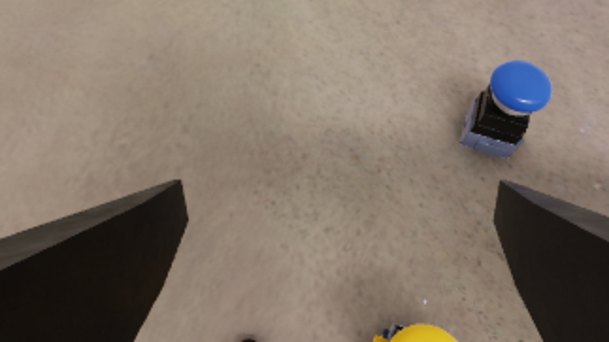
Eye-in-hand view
Prompt: In the image from the wrist camera, what shift lines the gripper up on pixel [266, 329]? No need to be exact. Answer in a sentence.
Response: For the TCP to aim directly at pixel [266, 329], the required in-plane correction is 5cm to the left and 15cm down.

